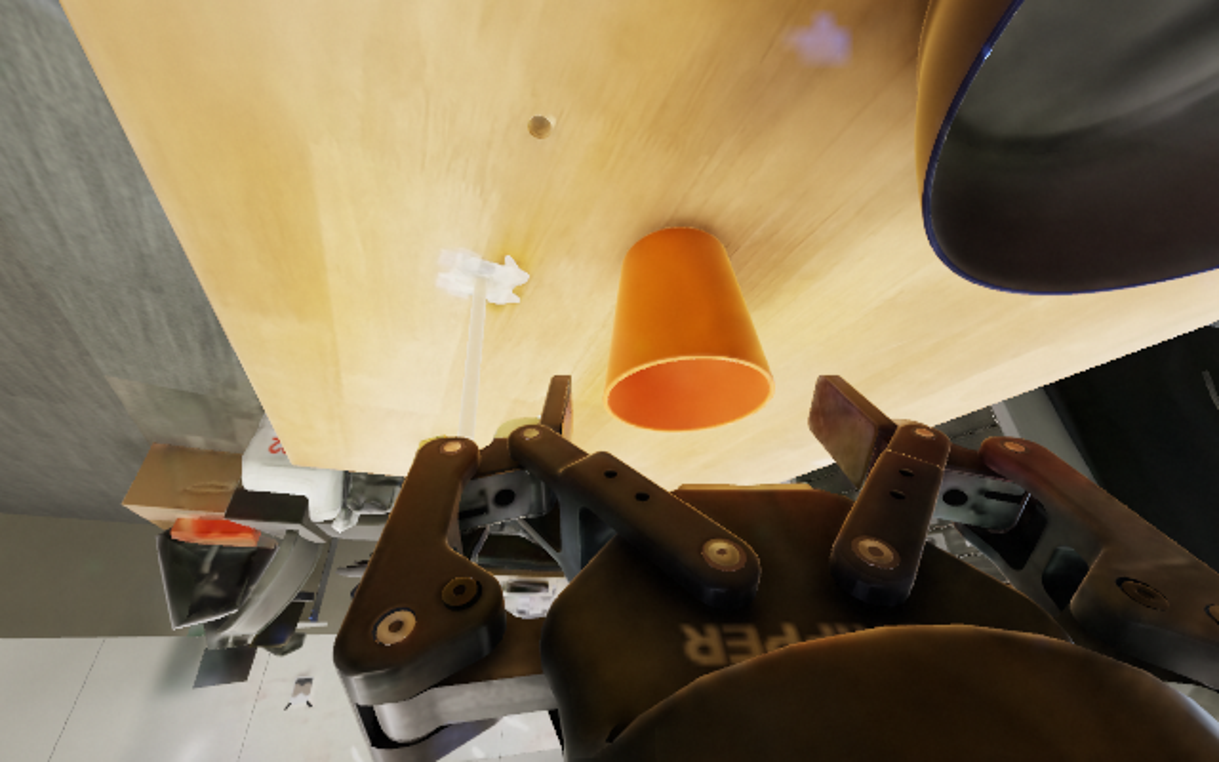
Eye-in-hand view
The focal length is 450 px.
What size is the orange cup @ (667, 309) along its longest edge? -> around 101 millimetres
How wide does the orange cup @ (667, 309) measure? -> around 65 millimetres
